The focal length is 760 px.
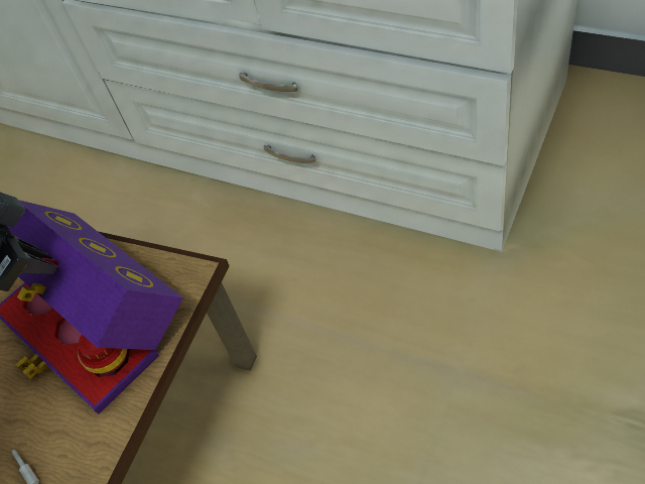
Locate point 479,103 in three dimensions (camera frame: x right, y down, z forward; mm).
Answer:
(229, -202, 1107)

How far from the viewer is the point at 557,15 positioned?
131.1 centimetres

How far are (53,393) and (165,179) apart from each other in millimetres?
707

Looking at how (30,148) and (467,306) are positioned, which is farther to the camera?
(30,148)

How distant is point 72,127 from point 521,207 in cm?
100.1

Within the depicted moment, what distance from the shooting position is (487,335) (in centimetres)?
132.0

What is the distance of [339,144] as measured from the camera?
133.9cm

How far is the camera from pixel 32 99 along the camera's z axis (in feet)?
5.493

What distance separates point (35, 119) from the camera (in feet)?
5.787

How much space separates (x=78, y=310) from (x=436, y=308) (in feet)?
2.141

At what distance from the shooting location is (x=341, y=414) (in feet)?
4.183

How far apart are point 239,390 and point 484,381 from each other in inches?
16.60

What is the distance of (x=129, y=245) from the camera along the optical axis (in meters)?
1.182

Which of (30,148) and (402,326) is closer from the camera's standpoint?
(402,326)

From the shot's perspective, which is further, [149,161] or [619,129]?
[149,161]

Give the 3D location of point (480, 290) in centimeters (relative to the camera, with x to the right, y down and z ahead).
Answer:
(28.6, 8.9, 137.5)

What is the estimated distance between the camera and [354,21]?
1.101 metres

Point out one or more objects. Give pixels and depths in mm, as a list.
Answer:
- white drawer (196, 135): 1517 mm
- round red container (115, 355): 1009 mm
